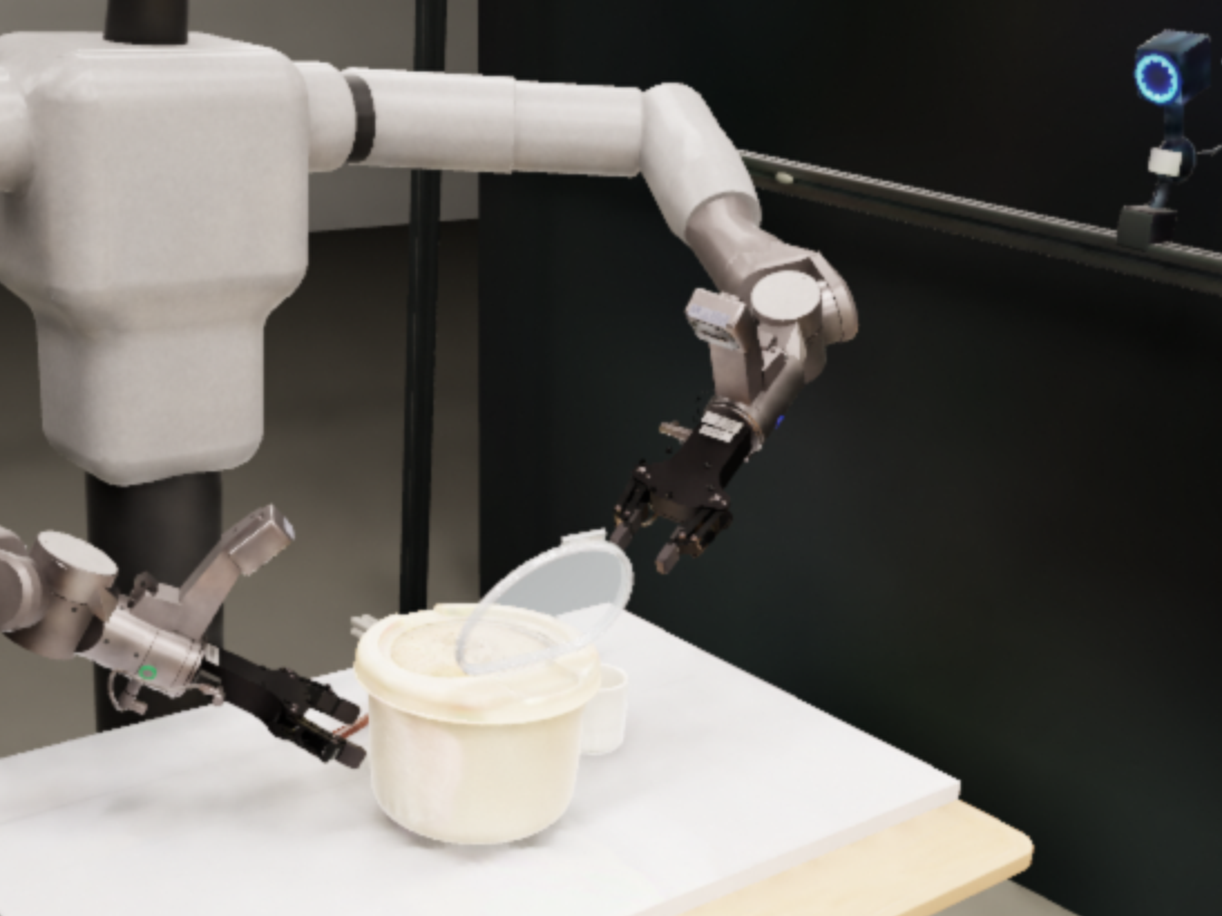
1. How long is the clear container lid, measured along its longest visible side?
0.21 m
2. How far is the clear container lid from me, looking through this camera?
1.45 m
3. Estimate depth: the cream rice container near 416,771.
1.43 m
